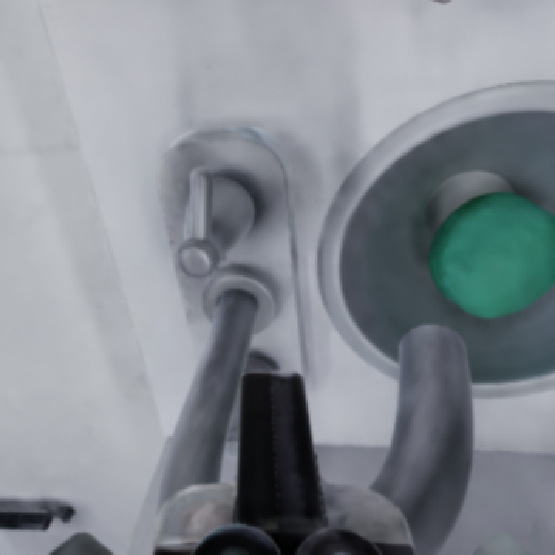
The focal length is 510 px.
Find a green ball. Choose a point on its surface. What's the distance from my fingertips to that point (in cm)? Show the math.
Where the fingertips would meet: pixel (271, 407), depth ≈ 10.7 cm
Green ball: pixel (490, 245), depth ≈ 23.8 cm
Ahead = object depth - fingertip depth = 23.8 - 10.7 = 13.1 cm
Right of the fingertips ≈ 10.9 cm
Down from the fingertips ≈ -4.2 cm
Total distance = √(ahead² + right² + down²) = √(13.1² + 10.9² + (-4.2)²) = 17.6 cm
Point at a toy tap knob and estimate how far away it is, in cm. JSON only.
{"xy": [200, 249], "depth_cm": 17.8}
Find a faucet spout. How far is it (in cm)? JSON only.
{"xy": [435, 394], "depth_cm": 12.8}
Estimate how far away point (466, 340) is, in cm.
29.1
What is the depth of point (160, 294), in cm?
27.4
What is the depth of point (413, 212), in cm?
28.9
